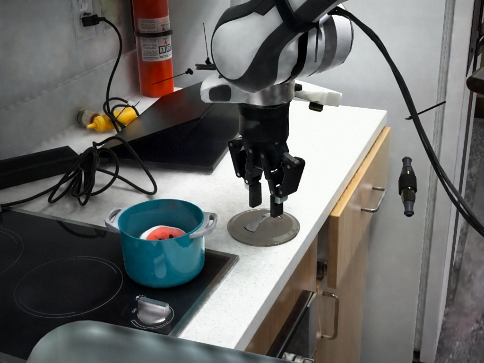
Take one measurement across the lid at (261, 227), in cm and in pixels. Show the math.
True span ≈ 11.2 cm
Edge pixels: (226, 227), (300, 227)
Span in pixels = 300 − 226 = 74 px
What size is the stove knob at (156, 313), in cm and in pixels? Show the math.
True span ≈ 4.1 cm
Edge pixels: (138, 308), (169, 317)
Span in pixels = √((169 − 138)² + (317 − 308)²) = 32 px
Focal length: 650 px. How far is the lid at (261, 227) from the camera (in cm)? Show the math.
Depth = focal length × true span / span in pixels = 650 × 11.2 / 74 = 98.4 cm
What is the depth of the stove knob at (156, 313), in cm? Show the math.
Depth = focal length × true span / span in pixels = 650 × 4.1 / 32 = 83.3 cm
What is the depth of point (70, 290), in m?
0.851
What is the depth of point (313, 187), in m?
1.123
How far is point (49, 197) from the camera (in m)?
1.059
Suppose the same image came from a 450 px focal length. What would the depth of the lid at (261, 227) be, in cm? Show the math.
Depth = focal length × true span / span in pixels = 450 × 11.2 / 74 = 68.1 cm
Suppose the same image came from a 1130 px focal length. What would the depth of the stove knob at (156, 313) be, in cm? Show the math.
Depth = focal length × true span / span in pixels = 1130 × 4.1 / 32 = 144.8 cm
